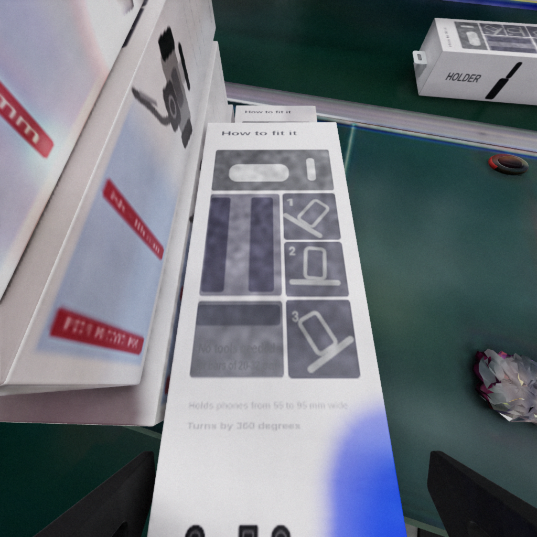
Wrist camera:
**Question:** Tell me whether point [444, 233] is left or right of the end effector. Answer in JSON.
**Answer:** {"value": "right"}

**Question:** Tell me whether the white box located at [256, 255] is left or right of the end effector. Answer in JSON.
**Answer:** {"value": "left"}

**Question:** Tell me whether the crumpled scrap is left or right of the end effector. Answer in JSON.
**Answer:** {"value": "right"}

**Question:** Tell me whether point [397, 257] is left or right of the end effector. Answer in JSON.
**Answer:** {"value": "right"}

**Question:** Tell me whether point [205, 155] is left or right of the end effector. Answer in JSON.
**Answer:** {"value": "left"}

